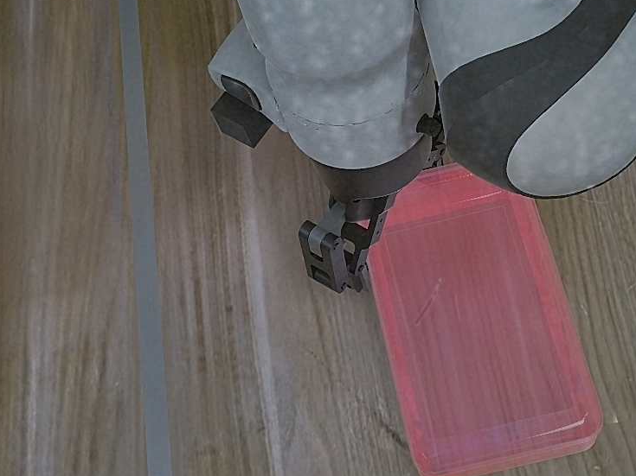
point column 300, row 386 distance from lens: 73.1 centimeters
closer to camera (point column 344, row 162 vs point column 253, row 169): Point column 344, row 162
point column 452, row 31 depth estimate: 46.7 centimeters
